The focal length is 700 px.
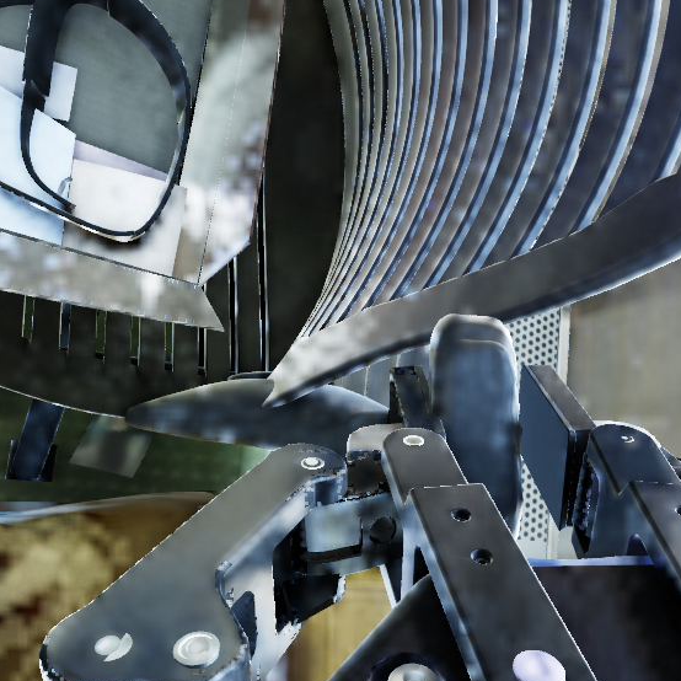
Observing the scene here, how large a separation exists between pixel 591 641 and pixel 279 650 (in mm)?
50

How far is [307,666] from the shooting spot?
1.075 feet

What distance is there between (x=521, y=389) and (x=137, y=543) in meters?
0.487

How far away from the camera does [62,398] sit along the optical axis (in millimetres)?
517

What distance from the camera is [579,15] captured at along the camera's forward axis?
0.336 meters

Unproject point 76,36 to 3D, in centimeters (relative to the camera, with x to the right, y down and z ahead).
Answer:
(-20.7, -23.8, 56.3)

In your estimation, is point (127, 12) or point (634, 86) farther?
point (127, 12)

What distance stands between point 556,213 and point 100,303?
0.707 ft

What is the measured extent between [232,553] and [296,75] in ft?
2.024

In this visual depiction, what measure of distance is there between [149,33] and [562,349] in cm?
38.3

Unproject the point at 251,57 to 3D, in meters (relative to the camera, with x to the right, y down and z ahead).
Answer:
(-0.055, -0.173, 0.437)

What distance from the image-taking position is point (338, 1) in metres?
0.584

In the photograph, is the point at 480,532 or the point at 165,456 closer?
the point at 480,532

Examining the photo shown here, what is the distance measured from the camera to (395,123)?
0.486 meters

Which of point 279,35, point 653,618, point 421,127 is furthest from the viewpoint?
point 421,127

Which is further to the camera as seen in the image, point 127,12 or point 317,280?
point 317,280

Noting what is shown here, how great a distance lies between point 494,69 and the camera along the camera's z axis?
38.1 centimetres

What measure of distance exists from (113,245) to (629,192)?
37.2 cm

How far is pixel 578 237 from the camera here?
26.4 cm

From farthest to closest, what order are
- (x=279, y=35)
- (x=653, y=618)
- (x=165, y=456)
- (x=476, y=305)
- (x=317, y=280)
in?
1. (x=165, y=456)
2. (x=317, y=280)
3. (x=279, y=35)
4. (x=476, y=305)
5. (x=653, y=618)

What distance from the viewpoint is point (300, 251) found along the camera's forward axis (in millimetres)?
616

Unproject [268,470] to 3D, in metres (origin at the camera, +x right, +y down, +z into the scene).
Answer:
(-0.012, 0.021, 0.114)

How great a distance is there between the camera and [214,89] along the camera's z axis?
1.748 ft
